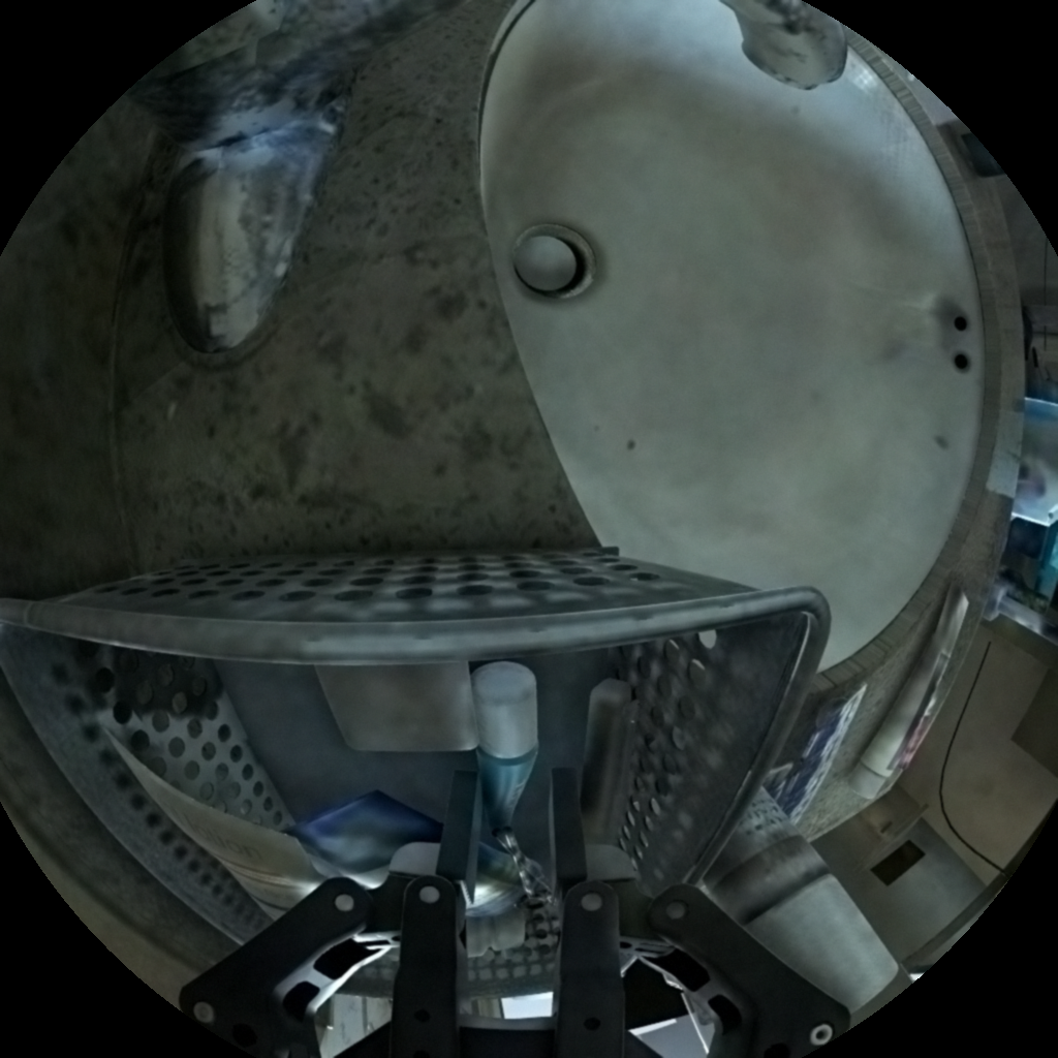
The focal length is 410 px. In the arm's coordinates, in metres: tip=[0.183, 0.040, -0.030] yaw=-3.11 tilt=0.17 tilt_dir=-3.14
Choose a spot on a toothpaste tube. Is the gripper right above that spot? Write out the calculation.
Toothpaste tube: pixel (881, 757)
Spot straight below the gripper: (512, 770)
Gap right in the picture: about 0.253 m
Gap up in the picture: about -0.094 m (measured in the arm's xy plane; from this camera angle, the point appears above the landing spot)
Picture right, in the arm's axes = (cos(yaw), sin(yaw)) = (cos(-3.11), sin(-3.11)) = (-1.000, -0.032)
Picture up, in the arm's axes = (-sin(yaw), cos(yaw)) = (0.032, -1.000)
Move = gap right * picture right + gap up * picture up = 0.253 * (-1.000, -0.032) + (-0.094) * (0.032, -1.000) = (-0.256, 0.086) m
New position = tip + move = (0.183, 0.040) + (-0.256, 0.086) = (-0.073, 0.126) m
Length of the move = sqrt((-0.256)^2 + 0.086^2) = 0.270 m
Lined up (within 0.02 m)? 0.270 >= 0.02, so no
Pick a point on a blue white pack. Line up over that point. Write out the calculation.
Blue white pack: pixel (829, 719)
Spot straight below the gripper: (512, 770)
Gap right in the picture: about 0.140 m
Gap up in the picture: about -0.011 m (measured in the arm's xy plane; from this camera angle, the point appears above the landing spot)
Picture right, in the arm's axes = (cos(yaw), sin(yaw)) = (cos(-3.11), sin(-3.11)) = (-1.000, -0.032)
Picture up, in the arm's axes = (-sin(yaw), cos(yaw)) = (0.032, -1.000)
Move = gap right * picture right + gap up * picture up = 0.140 * (-1.000, -0.032) + (-0.011) * (0.032, -1.000) = (-0.140, 0.007) m
New position = tip + move = (0.183, 0.040) + (-0.140, 0.007) = (0.043, 0.047) m
Length of the move = sqrt((-0.140)^2 + 0.007^2) = 0.140 m
Lined up before moving (within 0.02 m)? 0.140 >= 0.02, so no
